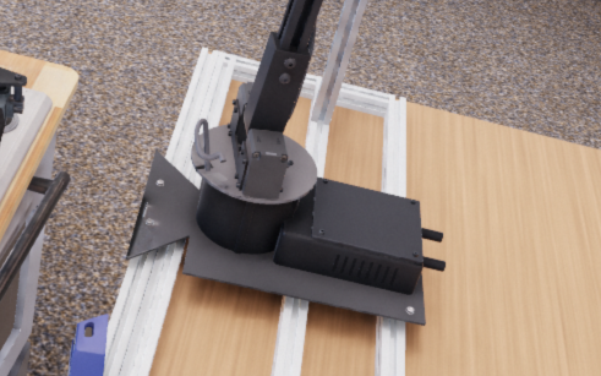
When pixel x=17, y=322 and pixel x=535, y=78 are compared by distance to the camera, the closer is pixel x=17, y=322.
From the lens, pixel x=362, y=348 is about 0.876 m away.
Pixel x=351, y=268 sits 0.875 m from the camera.
Pixel x=213, y=245 and pixel x=70, y=139 differ in depth, and the closer of them is pixel x=213, y=245.
